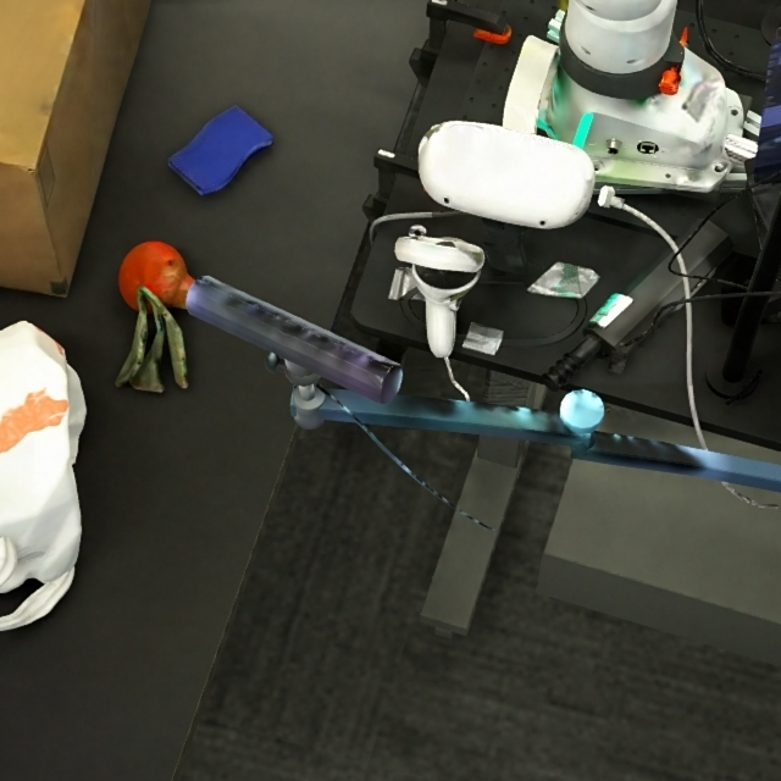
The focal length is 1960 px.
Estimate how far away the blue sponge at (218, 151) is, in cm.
249.3
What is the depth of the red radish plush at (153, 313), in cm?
224.9
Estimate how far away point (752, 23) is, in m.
2.291
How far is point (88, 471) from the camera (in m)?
2.174
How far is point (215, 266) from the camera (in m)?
2.301
